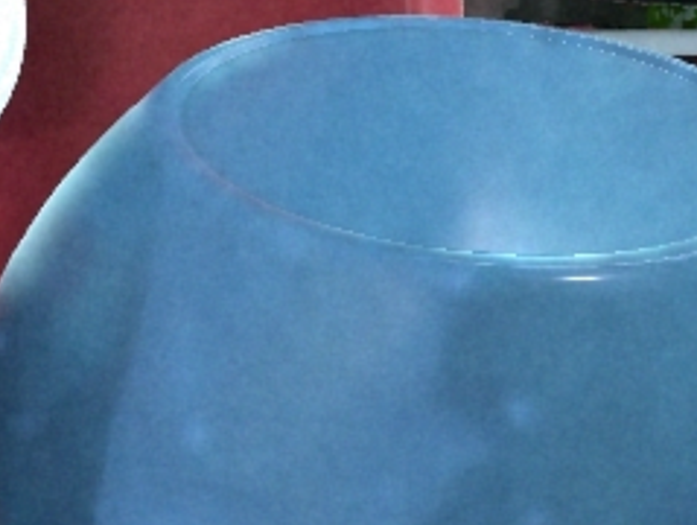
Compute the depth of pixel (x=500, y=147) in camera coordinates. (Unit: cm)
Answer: 10.3
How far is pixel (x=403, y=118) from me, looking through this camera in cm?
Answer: 10.7
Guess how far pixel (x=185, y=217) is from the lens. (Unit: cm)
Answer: 9.2
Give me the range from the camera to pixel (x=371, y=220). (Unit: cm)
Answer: 9.0
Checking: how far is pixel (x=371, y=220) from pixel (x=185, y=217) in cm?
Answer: 1.4
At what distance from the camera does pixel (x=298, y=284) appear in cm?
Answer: 8.5
